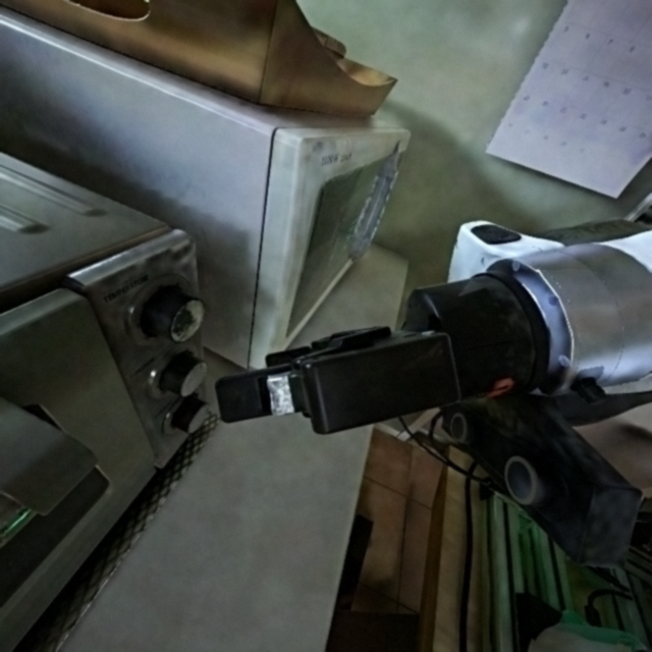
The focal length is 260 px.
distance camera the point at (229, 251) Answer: 10.2 in
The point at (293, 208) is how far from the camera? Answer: 8.2 in
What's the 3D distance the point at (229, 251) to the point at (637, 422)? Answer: 56.4 in
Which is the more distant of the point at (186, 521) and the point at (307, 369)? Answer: the point at (186, 521)
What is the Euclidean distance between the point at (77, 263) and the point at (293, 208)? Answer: 5.6 in
